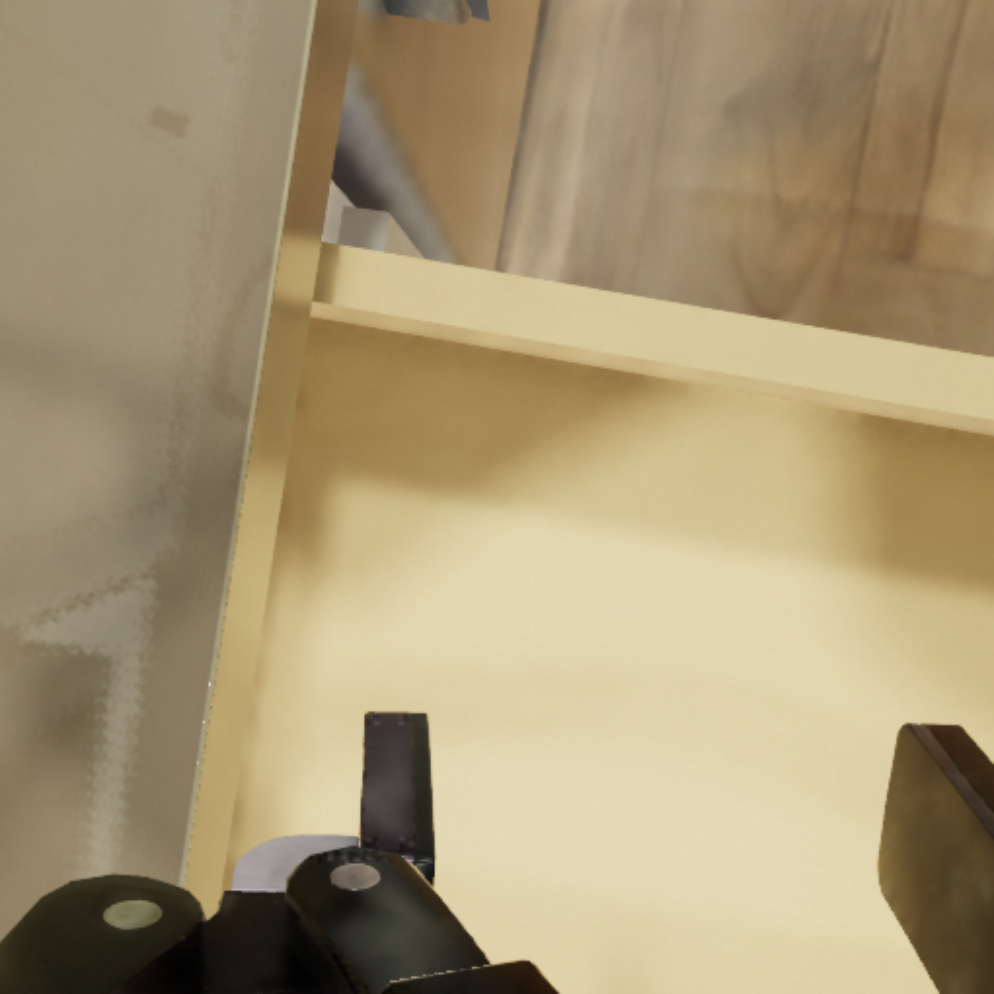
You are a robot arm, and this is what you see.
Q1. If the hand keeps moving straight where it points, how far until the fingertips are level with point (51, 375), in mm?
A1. Around 73 millimeters.

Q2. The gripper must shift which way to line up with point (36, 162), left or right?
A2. Left.

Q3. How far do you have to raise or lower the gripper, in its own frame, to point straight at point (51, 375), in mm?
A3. 36 millimeters up.

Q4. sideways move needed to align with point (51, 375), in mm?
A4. 85 millimeters to the left.

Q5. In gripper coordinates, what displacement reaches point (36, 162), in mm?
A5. 86 millimeters to the left, 68 millimeters up, 79 millimeters forward.

